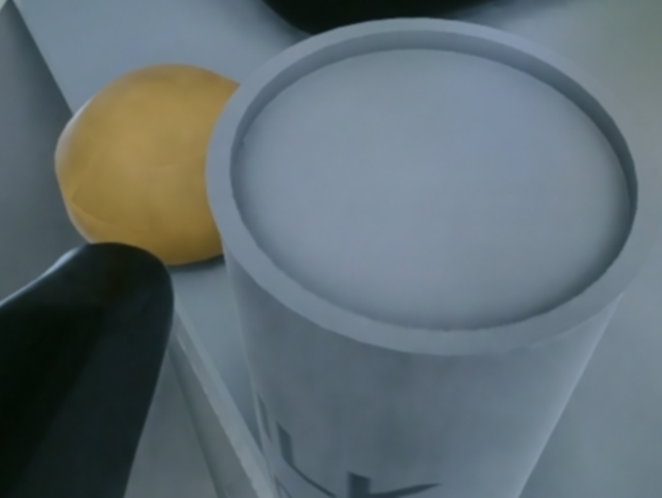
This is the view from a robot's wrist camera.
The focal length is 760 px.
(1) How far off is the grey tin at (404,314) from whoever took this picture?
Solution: Approximately 74 millimeters.
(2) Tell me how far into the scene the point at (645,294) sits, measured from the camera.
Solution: Approximately 190 millimeters.
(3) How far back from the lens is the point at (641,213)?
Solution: I'd say 77 millimeters.
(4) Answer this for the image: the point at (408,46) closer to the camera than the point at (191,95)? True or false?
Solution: true
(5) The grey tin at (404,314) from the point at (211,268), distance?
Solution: Roughly 129 millimeters.
